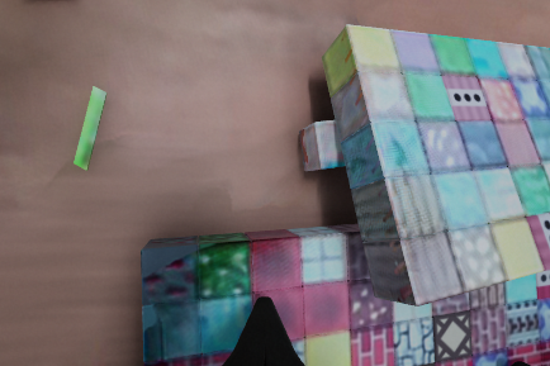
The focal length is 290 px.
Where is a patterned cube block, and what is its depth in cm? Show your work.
Position in the image: (541, 175)
Edges: (450, 36), (518, 278)
Span in the image = sqrt((518 - 450)**2 + (278 - 36)**2) = 251 px
Physical span ~ 9.9 cm
Distance from the camera = focal length * physical span / span in the image = 290 * 9.9 / 251 = 11.4 cm
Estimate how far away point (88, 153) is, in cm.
11.6
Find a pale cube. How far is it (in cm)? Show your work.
Position in the image: (313, 141)
Edges: (318, 121), (324, 168)
Span in the image = sqrt((324 - 318)**2 + (168 - 121)**2) = 47 px
Physical span ~ 2.0 cm
Distance from the camera = focal length * physical span / span in the image = 290 * 2.0 / 47 = 12.3 cm
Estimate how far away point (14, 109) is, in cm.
11.3
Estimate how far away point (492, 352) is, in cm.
13.4
